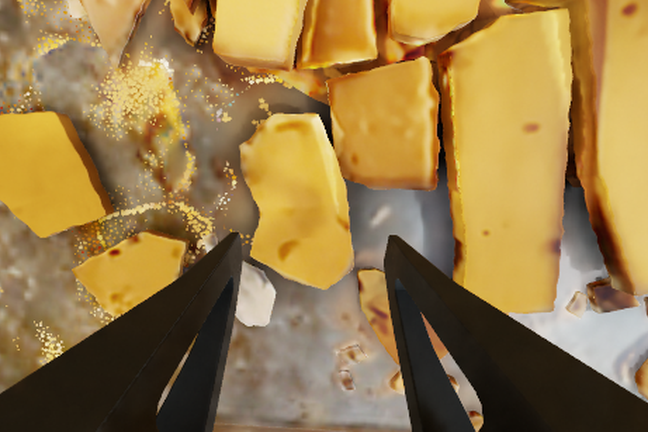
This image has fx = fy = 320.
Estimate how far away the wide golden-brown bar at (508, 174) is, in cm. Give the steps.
Actual size ≈ 12.9 cm
Endpoints: (502, 15), (514, 313)
Apparent size = sqrt((514 - 502)^2 + (313 - 15)^2) = 298 px
Depth = focal length * actual size / apparent size = 320 * 12.9 / 298 = 13.9 cm
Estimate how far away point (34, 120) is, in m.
0.14
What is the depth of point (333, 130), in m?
0.14
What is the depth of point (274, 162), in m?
0.14
